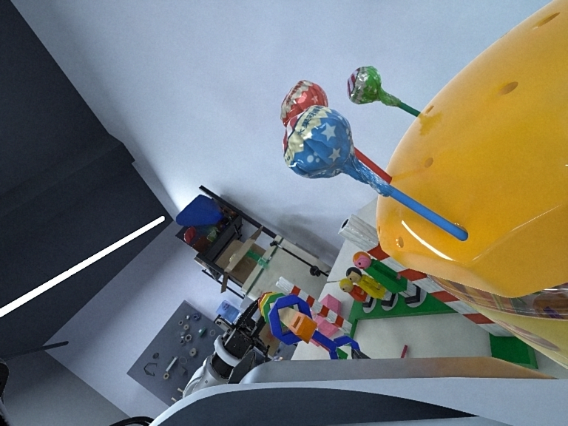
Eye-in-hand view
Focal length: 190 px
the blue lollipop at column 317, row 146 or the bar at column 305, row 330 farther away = the bar
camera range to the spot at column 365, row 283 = 37.5cm
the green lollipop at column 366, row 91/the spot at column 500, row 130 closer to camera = the spot at column 500, row 130
